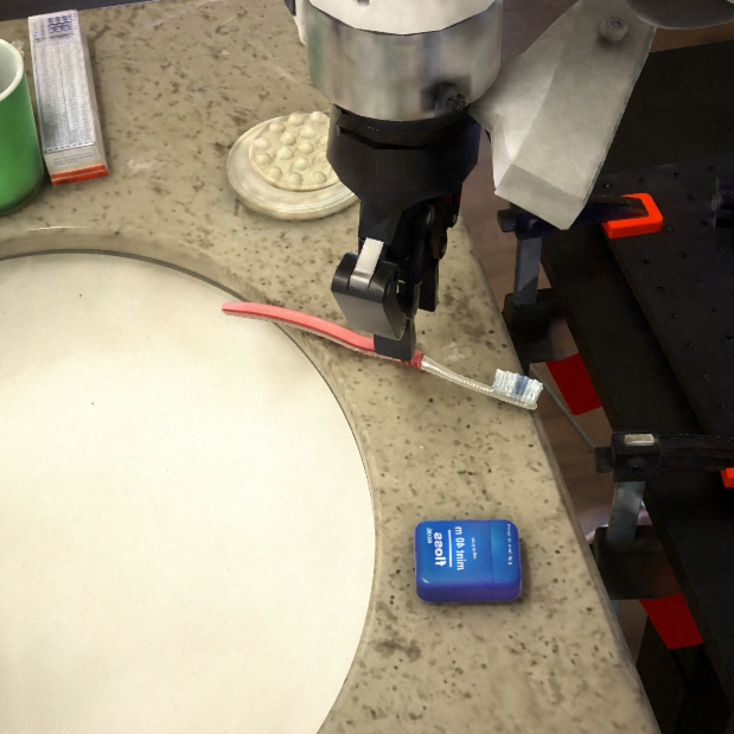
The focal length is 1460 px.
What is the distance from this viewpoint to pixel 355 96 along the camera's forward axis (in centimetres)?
63.0

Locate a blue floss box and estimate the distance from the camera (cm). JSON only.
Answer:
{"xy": [477, 554], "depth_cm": 71.4}

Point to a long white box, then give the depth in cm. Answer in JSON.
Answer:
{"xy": [57, 81], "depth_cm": 94.3}

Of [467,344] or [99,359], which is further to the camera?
[99,359]

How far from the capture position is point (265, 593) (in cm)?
85.1

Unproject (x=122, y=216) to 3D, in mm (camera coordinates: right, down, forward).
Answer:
(-151, -93, 903)

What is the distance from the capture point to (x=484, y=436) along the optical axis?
78.4cm

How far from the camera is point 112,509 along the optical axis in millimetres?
910

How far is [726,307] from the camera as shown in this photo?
923 millimetres

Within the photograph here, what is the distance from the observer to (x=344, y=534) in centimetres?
84.1

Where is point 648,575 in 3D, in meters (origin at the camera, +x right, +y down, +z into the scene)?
(0.173, 0.129, 0.899)

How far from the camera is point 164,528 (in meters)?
0.896

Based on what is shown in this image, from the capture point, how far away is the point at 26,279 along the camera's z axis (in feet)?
3.044

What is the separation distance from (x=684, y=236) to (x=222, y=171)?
1.010 feet

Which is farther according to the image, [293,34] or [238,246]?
[293,34]

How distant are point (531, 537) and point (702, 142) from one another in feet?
1.398

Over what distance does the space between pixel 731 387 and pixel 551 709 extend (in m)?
0.283

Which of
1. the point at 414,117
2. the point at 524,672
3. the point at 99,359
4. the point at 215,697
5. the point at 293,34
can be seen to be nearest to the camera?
the point at 414,117

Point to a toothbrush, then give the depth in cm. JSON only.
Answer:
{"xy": [515, 391], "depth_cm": 79.1}

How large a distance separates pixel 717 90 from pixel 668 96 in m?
0.038
